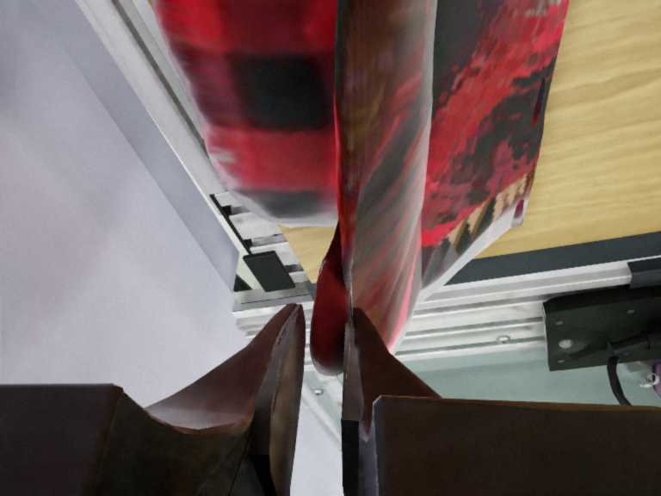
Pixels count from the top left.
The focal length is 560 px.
Input: Relative to the camera, is the surface at <181, 27> nearer than the surface at <257, 253>? Return a boolean.
Output: true
Input: what is distance of the surface at <565, 108> to the camera
No need to be exact. Answer in a sentence.
Output: The camera is 9in from the surface at <565, 108>.
Input: Estimate, in the real 3D scene, the distance from the surface at <550, 313> to the surface at <181, 27>. No need to be exact. Tell me briefly.
Output: Close to 10in.
Input: From this vantage point, how far off is the surface at <550, 313>? No need to be exact. Tell me briefly.
Output: Around 13in.
Input: So which is further, the surface at <135, 75> or the surface at <615, 285>? Answer in a sentence.
Output: The surface at <615, 285> sits farther back.
Input: Estimate the camera's range to the surface at <560, 235>. No need to be exact. Tell me briefly.
Output: About 12in.
